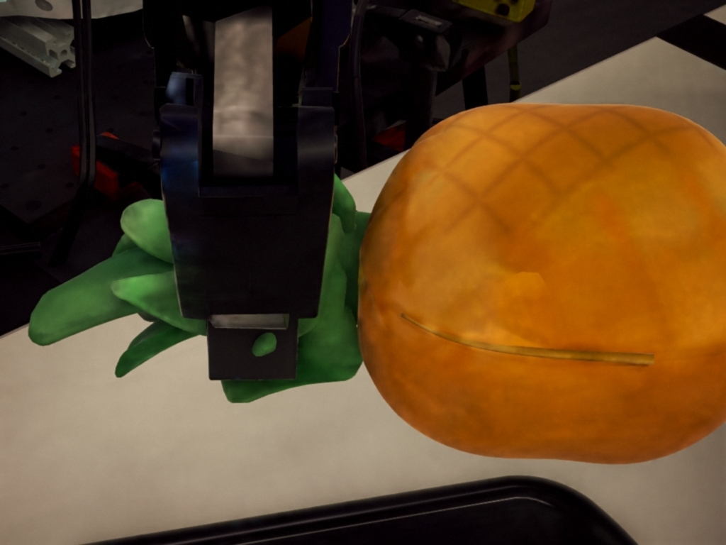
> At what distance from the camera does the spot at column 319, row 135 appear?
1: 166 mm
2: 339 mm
1
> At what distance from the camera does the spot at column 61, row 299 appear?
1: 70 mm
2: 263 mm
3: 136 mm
2
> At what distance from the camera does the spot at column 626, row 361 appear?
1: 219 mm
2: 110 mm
1
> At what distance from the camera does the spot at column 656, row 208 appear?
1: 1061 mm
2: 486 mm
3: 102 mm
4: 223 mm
4
